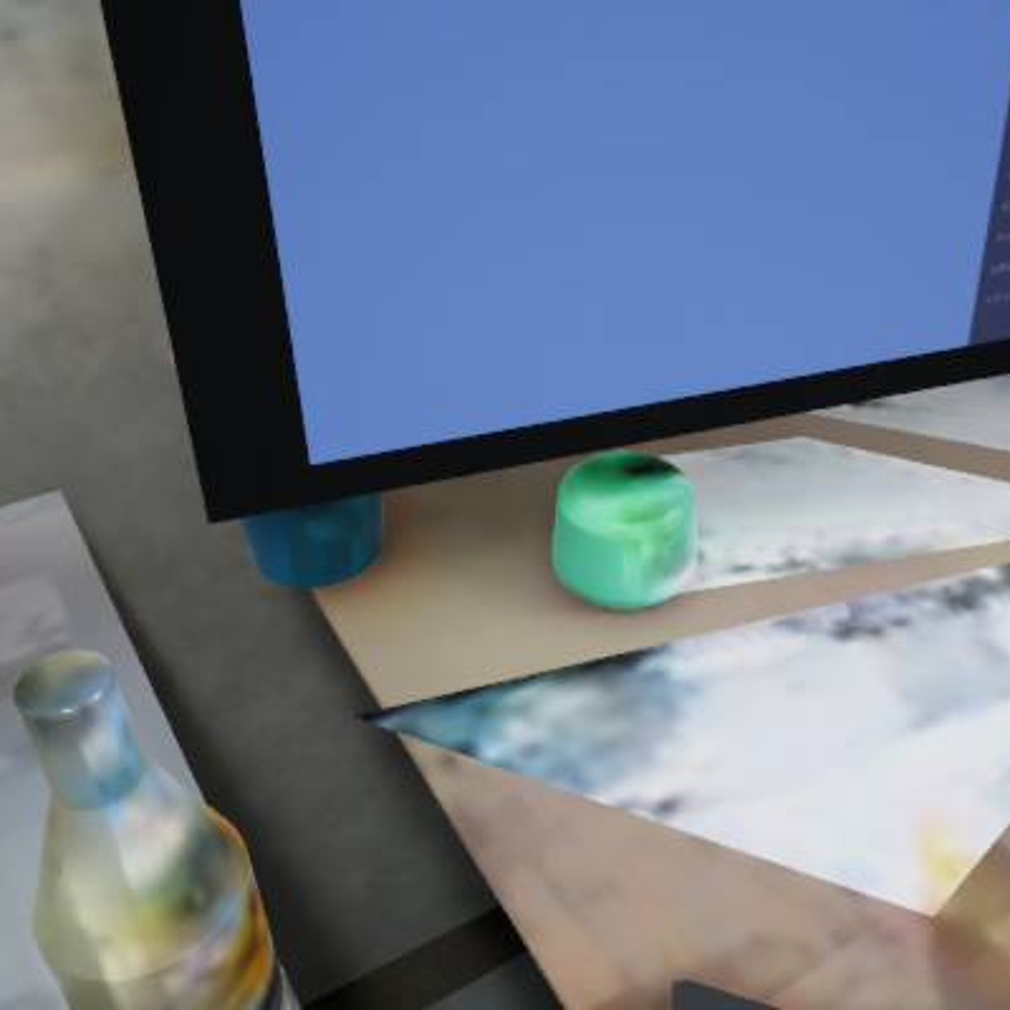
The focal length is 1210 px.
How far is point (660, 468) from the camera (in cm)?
60.0
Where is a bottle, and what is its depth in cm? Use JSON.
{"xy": [165, 869], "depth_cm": 36.3}
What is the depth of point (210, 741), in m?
1.001
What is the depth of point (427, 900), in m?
1.284
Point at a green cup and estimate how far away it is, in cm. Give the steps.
Position in the image: (632, 501)
Opposite edges: (626, 452), (626, 608)
Span in the image = 608 - 452 = 156 px
True span ≈ 7.9 cm
Distance from the camera = focal length · true span / span in the image = 1210 · 7.9 / 156 = 61.3 cm
